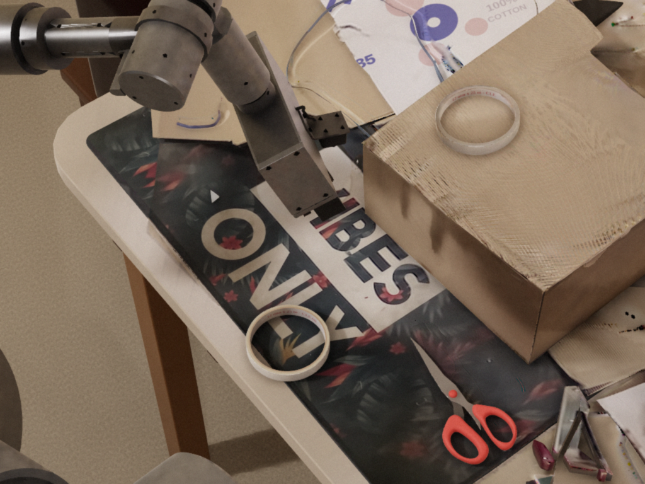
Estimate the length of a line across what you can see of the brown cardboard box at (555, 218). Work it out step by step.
True span ≈ 28.3 cm
Edges: (448, 77), (616, 297)
Apparent span = sqrt((616 - 448)^2 + (297 - 77)^2) = 277 px
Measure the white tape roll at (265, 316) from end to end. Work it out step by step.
True span ≈ 8.4 cm
Edges: (245, 342), (329, 342)
Apparent span = 329 - 245 = 84 px
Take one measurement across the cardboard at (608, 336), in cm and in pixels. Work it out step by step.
True span ≈ 7.7 cm
Edges: (592, 315), (637, 373)
Apparent span = sqrt((637 - 592)^2 + (373 - 315)^2) = 73 px
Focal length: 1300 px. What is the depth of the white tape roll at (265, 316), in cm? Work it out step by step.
Distance = focal length * true span / apparent span = 1300 * 8.4 / 84 = 130.0 cm
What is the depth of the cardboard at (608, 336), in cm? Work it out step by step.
Distance = focal length * true span / apparent span = 1300 * 7.7 / 73 = 137.1 cm
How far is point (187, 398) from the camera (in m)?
1.857
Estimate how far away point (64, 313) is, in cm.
223.9
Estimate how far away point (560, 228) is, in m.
1.231
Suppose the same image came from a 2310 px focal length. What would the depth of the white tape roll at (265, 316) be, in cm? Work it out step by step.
Distance = focal length * true span / apparent span = 2310 * 8.4 / 84 = 231.0 cm
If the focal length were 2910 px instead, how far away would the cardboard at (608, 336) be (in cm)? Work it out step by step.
Distance = focal length * true span / apparent span = 2910 * 7.7 / 73 = 306.9 cm
